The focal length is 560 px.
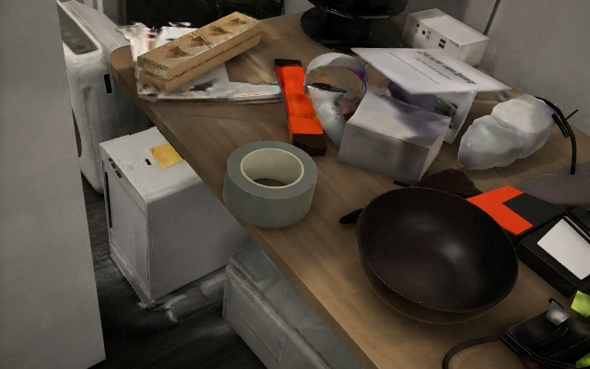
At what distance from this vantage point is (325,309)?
590 mm

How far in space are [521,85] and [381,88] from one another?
0.975 ft

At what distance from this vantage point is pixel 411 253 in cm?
65.8

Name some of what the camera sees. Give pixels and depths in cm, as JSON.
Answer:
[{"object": "dark bowl", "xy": [432, 257], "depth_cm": 65.7}, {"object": "pale carton", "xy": [376, 133], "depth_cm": 72.7}, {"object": "white plastic bag", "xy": [512, 120], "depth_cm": 78.4}]

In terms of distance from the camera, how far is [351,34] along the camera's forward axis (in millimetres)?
1033

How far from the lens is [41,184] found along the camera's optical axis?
0.520m

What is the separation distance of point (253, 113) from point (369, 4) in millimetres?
318

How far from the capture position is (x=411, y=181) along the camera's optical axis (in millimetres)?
755

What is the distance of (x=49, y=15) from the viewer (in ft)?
1.409

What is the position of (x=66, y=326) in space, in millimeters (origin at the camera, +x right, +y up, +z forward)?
(-269, -167, 664)

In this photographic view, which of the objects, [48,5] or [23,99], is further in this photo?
[23,99]

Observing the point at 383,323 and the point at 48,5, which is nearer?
the point at 48,5

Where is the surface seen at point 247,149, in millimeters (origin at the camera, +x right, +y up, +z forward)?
(-58, 42, 688)

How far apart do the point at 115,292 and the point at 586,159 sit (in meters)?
1.093

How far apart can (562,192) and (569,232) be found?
0.253ft

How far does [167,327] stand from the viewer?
53.49 inches

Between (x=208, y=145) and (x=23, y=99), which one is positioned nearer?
(x=23, y=99)

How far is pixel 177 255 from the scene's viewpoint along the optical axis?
1.332m
